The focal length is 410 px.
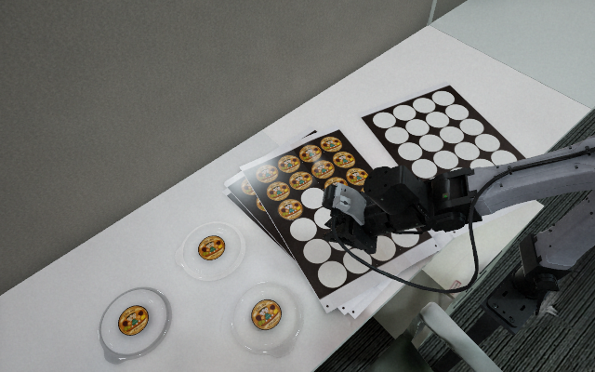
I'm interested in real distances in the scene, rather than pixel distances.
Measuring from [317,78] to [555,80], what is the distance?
0.73 meters

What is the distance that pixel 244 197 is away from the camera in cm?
104.4

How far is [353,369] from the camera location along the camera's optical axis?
148.0 centimetres

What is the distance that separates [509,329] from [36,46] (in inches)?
39.17

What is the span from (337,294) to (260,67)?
57.7 centimetres

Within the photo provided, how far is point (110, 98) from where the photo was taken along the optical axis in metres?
0.80

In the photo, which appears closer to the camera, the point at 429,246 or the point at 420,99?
the point at 429,246

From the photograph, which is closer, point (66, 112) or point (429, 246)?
point (66, 112)

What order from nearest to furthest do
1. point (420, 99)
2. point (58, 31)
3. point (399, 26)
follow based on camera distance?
point (58, 31) < point (420, 99) < point (399, 26)

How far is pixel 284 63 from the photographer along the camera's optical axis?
3.534 feet

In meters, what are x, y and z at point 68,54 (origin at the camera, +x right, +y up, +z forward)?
(-0.391, 0.224, 0.702)

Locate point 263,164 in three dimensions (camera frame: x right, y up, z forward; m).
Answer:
(-0.091, 0.059, 1.103)

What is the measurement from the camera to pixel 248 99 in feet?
3.52

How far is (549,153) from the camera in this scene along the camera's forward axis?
1.872 ft

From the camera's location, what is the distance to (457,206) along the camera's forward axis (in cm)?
61.4

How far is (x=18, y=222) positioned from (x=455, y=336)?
3.099 feet

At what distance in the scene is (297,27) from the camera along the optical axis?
102.8 cm
